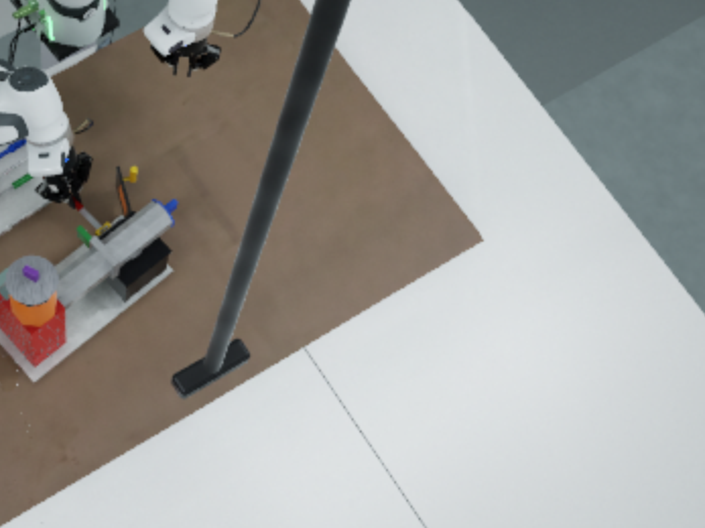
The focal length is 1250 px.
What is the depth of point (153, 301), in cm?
252.3
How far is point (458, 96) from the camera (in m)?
2.788
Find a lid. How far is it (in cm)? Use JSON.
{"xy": [31, 289], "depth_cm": 214.2}
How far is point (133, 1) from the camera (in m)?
3.690
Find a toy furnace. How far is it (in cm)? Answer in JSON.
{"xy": [135, 240], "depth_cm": 236.5}
